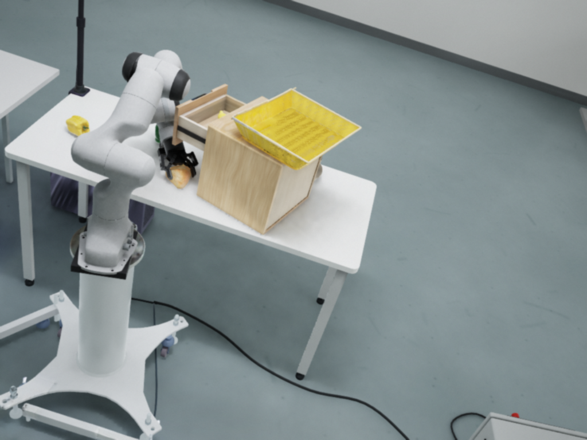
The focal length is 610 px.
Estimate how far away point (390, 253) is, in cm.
354.0
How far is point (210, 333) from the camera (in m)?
2.79
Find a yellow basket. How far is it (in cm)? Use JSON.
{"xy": [259, 128], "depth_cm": 215.3}
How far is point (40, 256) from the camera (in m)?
2.90
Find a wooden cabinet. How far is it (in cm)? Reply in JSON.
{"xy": [230, 165], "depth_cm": 215.7}
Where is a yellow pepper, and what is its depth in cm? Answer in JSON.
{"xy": [74, 124], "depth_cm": 238.8}
